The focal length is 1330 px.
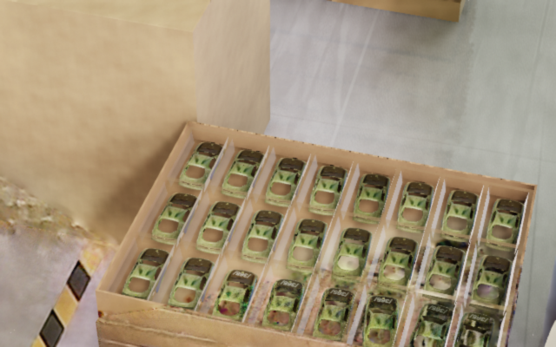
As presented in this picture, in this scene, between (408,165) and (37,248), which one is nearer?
(408,165)

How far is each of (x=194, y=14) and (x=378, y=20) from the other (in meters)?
1.07

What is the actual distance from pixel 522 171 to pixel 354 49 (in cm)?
56.8

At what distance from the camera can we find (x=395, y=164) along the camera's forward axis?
2.37 meters

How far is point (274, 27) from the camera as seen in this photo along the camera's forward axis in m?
3.32

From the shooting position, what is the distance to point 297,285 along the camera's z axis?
2163mm

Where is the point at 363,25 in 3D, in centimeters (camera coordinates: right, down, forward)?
(21.5, -37.1, 332.8)

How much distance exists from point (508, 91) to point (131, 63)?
1.09m

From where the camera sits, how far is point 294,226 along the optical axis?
2.29 m

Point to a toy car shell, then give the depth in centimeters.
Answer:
(480, 319), 210.9 centimeters

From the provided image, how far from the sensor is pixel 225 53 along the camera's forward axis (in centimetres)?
255.8

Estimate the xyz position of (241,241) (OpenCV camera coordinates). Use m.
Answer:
(-0.061, 0.116, 2.261)

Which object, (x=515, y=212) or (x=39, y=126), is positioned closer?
(x=515, y=212)

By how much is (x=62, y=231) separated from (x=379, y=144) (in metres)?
0.73

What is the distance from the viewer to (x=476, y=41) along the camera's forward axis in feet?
10.76

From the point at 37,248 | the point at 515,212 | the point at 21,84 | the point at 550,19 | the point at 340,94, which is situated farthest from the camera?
the point at 550,19

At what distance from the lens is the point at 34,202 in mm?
2729

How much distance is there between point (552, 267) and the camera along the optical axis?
2.70m
